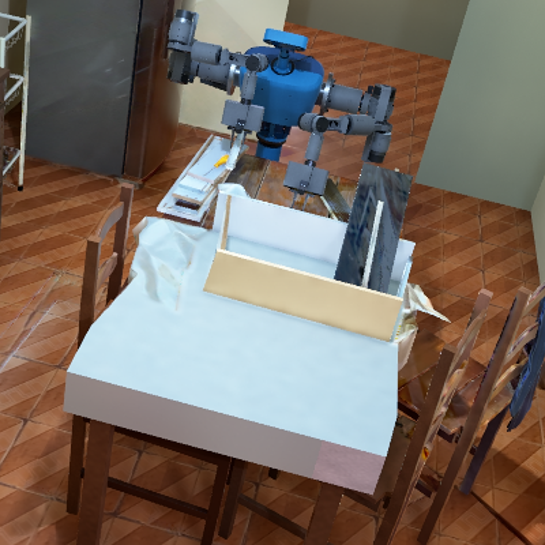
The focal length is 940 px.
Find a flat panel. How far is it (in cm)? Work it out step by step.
Location: (364, 241)
Edges: (348, 221), (400, 234)
Apparent size = √((400 - 348)² + (234 - 221)²) = 54 px
Physical size ≈ 16.3 cm
Distance = focal length · physical size / apparent size = 940 · 16.3 / 54 = 283.7 cm
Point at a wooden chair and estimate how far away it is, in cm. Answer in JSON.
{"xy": [487, 386], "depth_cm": 278.3}
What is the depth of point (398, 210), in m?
2.935
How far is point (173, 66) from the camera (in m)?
3.542
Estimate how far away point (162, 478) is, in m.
3.201
